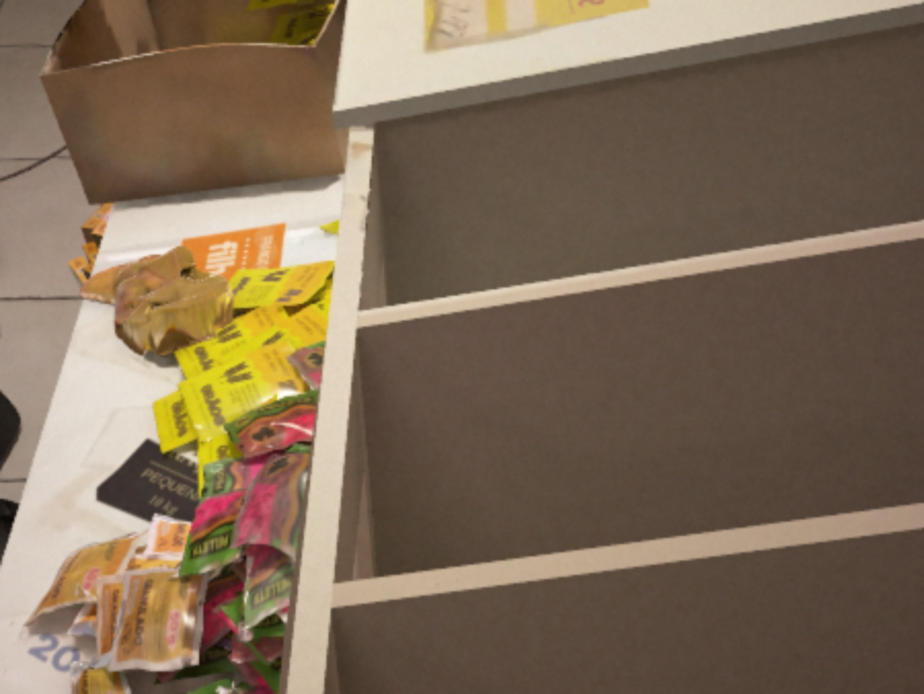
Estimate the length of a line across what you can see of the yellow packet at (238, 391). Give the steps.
Physical span ≈ 9.8 cm
Opposite edges: (189, 413), (295, 366)
Span in pixels = √((295 − 189)² + (413 − 366)²) = 116 px
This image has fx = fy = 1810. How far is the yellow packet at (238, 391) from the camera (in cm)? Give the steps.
Distance from the camera = focal length × physical span ÷ span in pixels = 1810 × 9.8 ÷ 116 = 152.9 cm
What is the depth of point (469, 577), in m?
0.77
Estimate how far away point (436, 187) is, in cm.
114.8
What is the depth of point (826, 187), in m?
1.14
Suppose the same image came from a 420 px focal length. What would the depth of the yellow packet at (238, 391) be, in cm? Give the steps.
Distance from the camera = focal length × physical span ÷ span in pixels = 420 × 9.8 ÷ 116 = 35.5 cm
